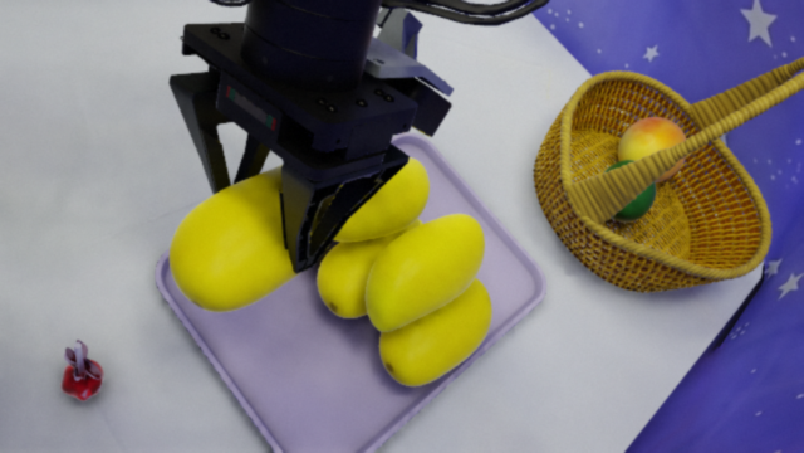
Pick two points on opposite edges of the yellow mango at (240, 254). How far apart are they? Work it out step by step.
True size ~ 6.1 cm
Opposite edges: (216, 193), (259, 300)
Apparent size = sqrt((259 - 216)**2 + (300 - 193)**2) = 115 px
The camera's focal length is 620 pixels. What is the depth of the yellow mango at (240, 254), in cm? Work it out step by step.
Distance = focal length * true size / apparent size = 620 * 6.1 / 115 = 32.9 cm
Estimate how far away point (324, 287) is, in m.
0.464
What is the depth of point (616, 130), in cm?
73.5
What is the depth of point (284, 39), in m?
0.258
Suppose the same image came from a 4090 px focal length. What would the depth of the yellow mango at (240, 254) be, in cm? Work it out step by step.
Distance = focal length * true size / apparent size = 4090 * 6.1 / 115 = 216.9 cm
